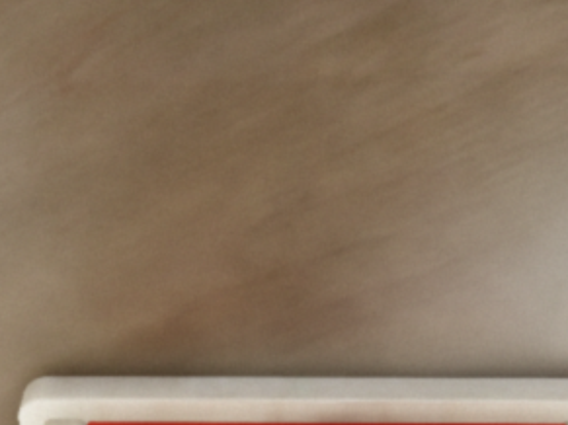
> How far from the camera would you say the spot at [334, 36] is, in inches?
Approx. 6.9 in.
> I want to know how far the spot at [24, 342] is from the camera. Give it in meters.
Approx. 0.205 m.
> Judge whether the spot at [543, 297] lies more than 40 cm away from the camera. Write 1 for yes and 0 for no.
0
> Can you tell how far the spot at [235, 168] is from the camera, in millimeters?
Approx. 187 mm.
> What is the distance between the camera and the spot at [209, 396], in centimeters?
Approx. 20.7 cm.
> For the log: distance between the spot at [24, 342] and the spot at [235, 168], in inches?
Approx. 2.7 in.
